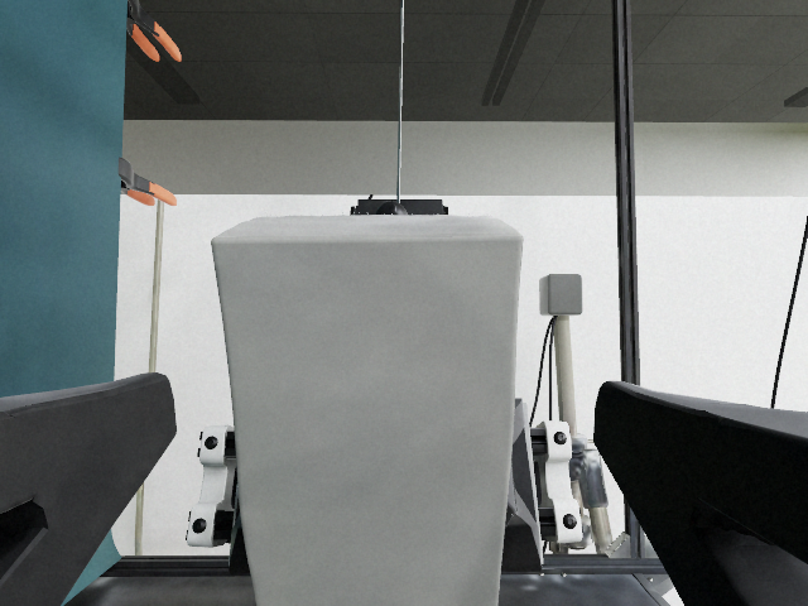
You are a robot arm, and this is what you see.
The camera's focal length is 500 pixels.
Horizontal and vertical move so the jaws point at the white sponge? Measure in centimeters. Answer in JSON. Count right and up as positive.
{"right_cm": -0.1, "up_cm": -1.8}
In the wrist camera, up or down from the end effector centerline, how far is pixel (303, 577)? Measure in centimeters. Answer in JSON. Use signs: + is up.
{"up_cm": -5.1}
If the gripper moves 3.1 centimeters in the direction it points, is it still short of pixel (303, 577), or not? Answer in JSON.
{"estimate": false}
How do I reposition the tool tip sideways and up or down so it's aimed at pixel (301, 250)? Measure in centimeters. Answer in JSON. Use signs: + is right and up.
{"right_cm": -1.5, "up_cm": 2.6}
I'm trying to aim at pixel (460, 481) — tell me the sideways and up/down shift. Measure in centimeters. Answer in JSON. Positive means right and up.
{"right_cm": 1.5, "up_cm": -2.5}
